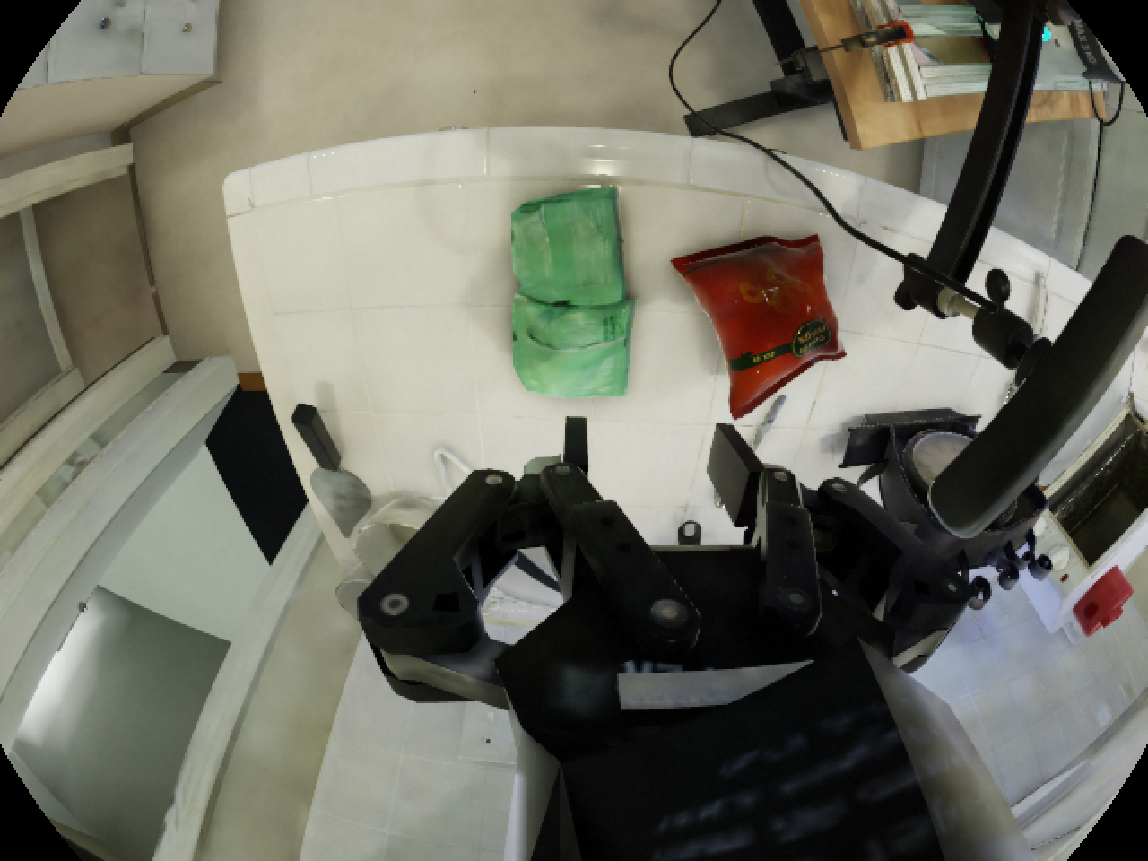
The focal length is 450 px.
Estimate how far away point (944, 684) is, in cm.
48.7
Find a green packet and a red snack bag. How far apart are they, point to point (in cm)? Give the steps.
Green packet: pixel (553, 314), depth ≈ 34.8 cm
Red snack bag: pixel (766, 302), depth ≈ 28.8 cm
Offset in the image plane ≈ 15.2 cm
Depth offset = 34.8 − 28.8 = 6.0 cm
Total distance = √(offset in the image plane² + depth offset²) = √(15.2² + 6.0²) = 16.3 cm
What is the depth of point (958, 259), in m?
0.175
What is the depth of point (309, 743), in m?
0.432
